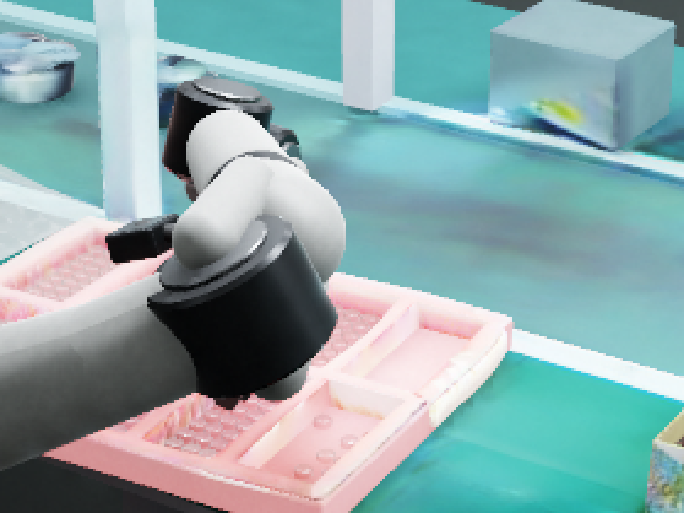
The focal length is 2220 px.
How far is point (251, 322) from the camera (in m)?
1.144
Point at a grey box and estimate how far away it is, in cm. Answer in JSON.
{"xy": [584, 94], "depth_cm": 215.3}
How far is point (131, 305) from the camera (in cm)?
116.9
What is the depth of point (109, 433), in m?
1.607
